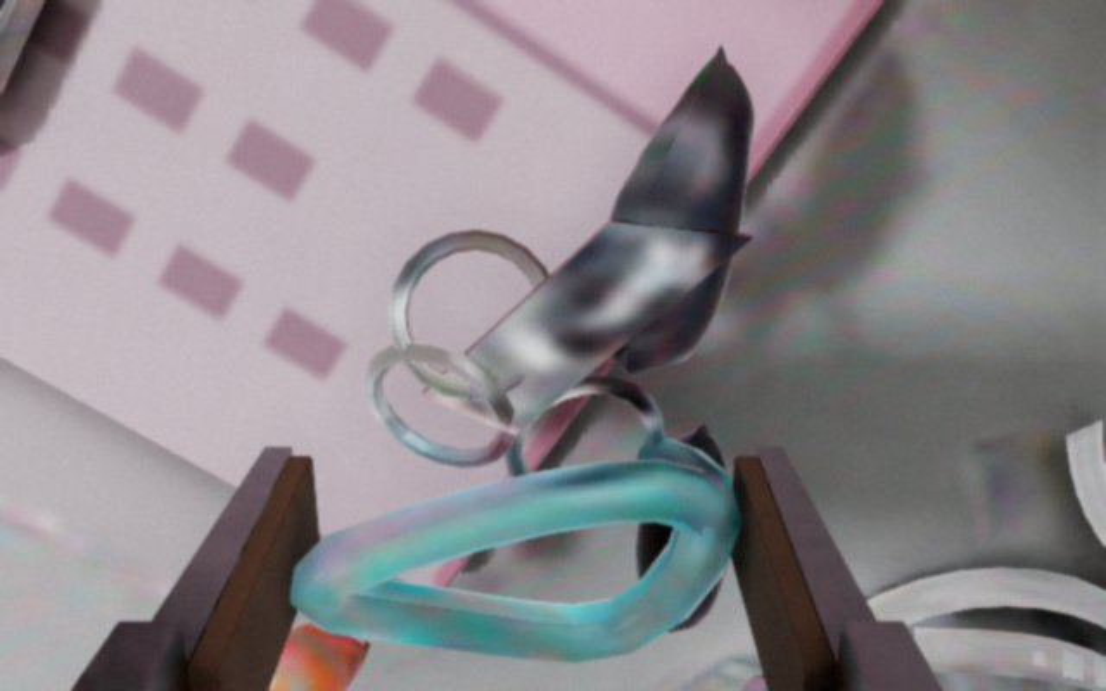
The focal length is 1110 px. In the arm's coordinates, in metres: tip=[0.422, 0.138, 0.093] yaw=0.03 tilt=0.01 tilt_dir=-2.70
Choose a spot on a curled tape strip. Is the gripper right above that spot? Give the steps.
Curled tape strip: pixel (1036, 659)
Spot straight below the gripper: (533, 365)
Offset right in the picture ≈ 0.097 m
Offset up in the picture ≈ -0.058 m
Picture right, in the arm's axes = (cos(yaw), sin(yaw)) = (cos(0.03), sin(0.03)) = (1.000, 0.030)
Picture up, in the arm's axes = (-sin(yaw), cos(yaw)) = (-0.030, 1.000)
Move = offset right × picture right + offset up × picture up = 0.097 × (1.000, 0.030) + (-0.058) × (-0.030, 1.000) = (0.099, -0.055) m
New position = tip + move = (0.422, 0.138) + (0.099, -0.055) = (0.521, 0.083) m
Distance to move = √(0.099² + (-0.055)²) = 0.113 m
Lined up (within 0.02 m)? 0.113 ≥ 0.02, so no
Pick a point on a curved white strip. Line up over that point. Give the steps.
Curved white strip: pixel (1065, 596)
Spot straight below the gripper: (533, 365)
Offset right in the picture ≈ 0.106 m
Offset up in the picture ≈ -0.050 m
Picture right, in the arm's axes = (cos(yaw), sin(yaw)) = (cos(0.03), sin(0.03)) = (1.000, 0.030)
Picture up, in the arm's axes = (-sin(yaw), cos(yaw)) = (-0.030, 1.000)
Move = offset right × picture right + offset up × picture up = 0.106 × (1.000, 0.030) + (-0.050) × (-0.030, 1.000) = (0.107, -0.047) m
New position = tip + move = (0.422, 0.138) + (0.107, -0.047) = (0.529, 0.091) m
Distance to move = √(0.107² + (-0.047)²) = 0.117 m
Lined up already (within 0.02 m)? 0.117 ≥ 0.02, so no
